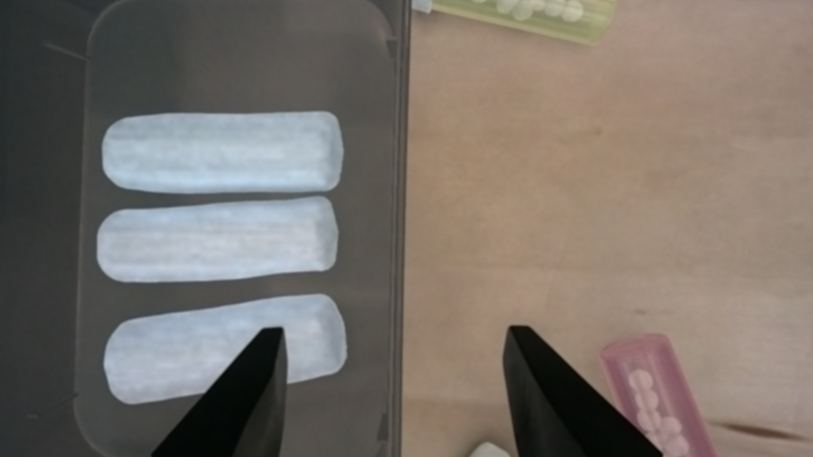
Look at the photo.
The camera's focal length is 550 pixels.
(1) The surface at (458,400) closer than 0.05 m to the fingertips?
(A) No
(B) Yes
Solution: (A)
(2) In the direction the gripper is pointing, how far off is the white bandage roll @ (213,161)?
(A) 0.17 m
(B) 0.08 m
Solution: (B)
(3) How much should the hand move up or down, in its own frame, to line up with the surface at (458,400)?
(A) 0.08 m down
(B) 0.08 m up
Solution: (A)
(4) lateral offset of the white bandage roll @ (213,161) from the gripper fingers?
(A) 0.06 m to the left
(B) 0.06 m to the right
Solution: (A)
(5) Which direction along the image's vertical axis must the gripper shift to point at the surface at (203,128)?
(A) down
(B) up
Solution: (B)
